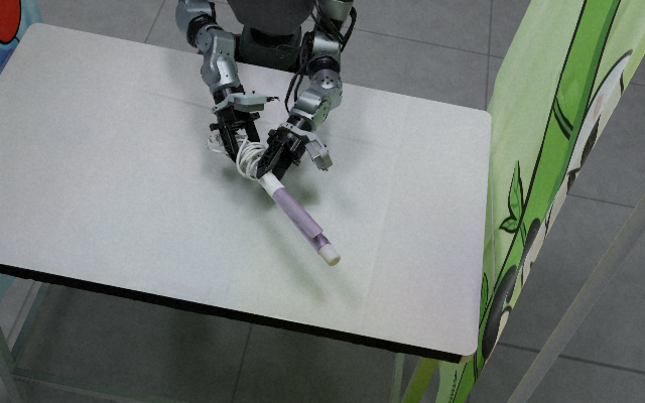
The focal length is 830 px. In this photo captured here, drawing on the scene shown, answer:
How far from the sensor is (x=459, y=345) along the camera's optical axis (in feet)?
4.684

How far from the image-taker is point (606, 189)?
269.8cm

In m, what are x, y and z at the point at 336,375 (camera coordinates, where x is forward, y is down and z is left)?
(2.183, 0.456, -0.036)

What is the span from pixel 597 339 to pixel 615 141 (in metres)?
0.807

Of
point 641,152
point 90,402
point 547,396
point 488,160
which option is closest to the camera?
point 488,160

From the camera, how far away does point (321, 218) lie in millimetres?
1565

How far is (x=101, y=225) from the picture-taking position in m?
1.500

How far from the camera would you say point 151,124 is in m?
1.663

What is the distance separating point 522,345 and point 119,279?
50.40 inches

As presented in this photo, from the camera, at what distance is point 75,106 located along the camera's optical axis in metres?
1.671

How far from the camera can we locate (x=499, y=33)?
3132 mm

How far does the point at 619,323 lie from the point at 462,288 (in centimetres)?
108.2

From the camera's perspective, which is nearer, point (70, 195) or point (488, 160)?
point (70, 195)

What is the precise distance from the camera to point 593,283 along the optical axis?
1.100 m

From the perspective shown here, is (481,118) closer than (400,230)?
No

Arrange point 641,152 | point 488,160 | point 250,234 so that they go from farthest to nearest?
point 641,152
point 488,160
point 250,234

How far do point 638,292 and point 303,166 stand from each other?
51.69 inches

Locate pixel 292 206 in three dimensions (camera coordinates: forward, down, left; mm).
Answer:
(1412, 8, 50)

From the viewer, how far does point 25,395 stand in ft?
6.653

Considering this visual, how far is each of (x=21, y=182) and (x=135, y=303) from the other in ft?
2.550

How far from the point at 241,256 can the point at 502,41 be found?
1.937 meters

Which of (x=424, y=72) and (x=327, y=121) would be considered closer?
(x=327, y=121)

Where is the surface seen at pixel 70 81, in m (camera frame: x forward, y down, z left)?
(1.713, -0.248, 0.519)
